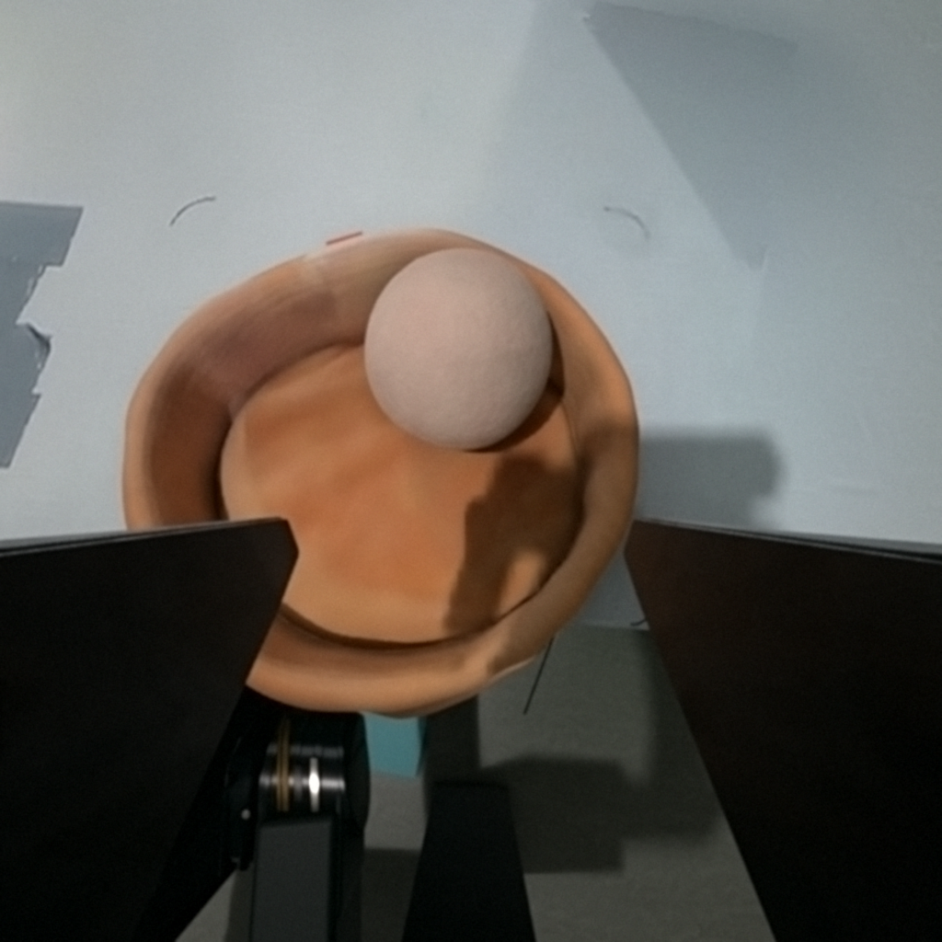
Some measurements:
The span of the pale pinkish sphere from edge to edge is 0.077 meters.
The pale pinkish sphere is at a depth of 0.170 meters.
